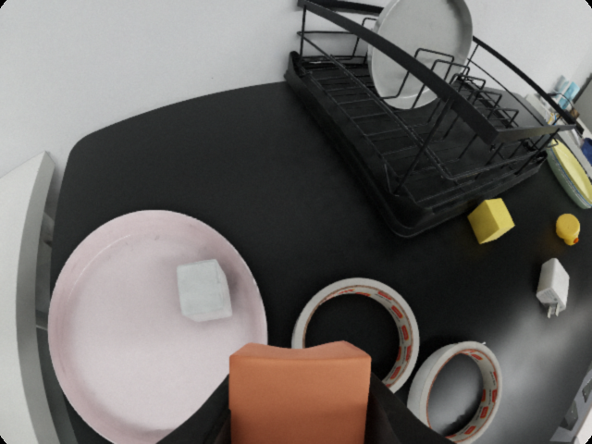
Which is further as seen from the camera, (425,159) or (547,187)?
(547,187)

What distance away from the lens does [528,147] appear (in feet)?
1.05

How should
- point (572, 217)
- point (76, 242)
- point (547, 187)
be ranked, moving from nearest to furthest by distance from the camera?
1. point (76, 242)
2. point (572, 217)
3. point (547, 187)

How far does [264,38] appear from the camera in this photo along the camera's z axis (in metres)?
0.28

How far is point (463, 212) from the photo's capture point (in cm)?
23.9

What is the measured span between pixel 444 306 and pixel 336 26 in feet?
1.27

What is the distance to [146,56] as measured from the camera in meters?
0.23

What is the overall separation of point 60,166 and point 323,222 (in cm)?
42.5

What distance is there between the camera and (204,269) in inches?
5.72

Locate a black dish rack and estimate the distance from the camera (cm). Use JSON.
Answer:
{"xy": [467, 116], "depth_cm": 11.8}

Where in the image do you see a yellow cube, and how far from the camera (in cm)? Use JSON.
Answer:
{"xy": [493, 224], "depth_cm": 19.7}

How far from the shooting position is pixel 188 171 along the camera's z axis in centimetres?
22.9

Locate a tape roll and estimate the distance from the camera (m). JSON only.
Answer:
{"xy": [394, 304], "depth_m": 0.168}

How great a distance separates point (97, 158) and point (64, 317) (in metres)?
0.19

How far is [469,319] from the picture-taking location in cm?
17.9

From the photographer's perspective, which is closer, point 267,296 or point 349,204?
point 267,296

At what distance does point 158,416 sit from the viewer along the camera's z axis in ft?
0.40

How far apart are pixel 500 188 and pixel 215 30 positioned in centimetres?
42.2

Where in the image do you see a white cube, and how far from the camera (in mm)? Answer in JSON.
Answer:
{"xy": [195, 293], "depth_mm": 137}

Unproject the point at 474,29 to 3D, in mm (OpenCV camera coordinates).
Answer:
(392, -423, 334)

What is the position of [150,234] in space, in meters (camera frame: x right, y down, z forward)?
(-0.123, 0.011, 0.188)

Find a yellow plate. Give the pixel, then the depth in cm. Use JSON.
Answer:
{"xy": [566, 163], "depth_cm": 34.0}
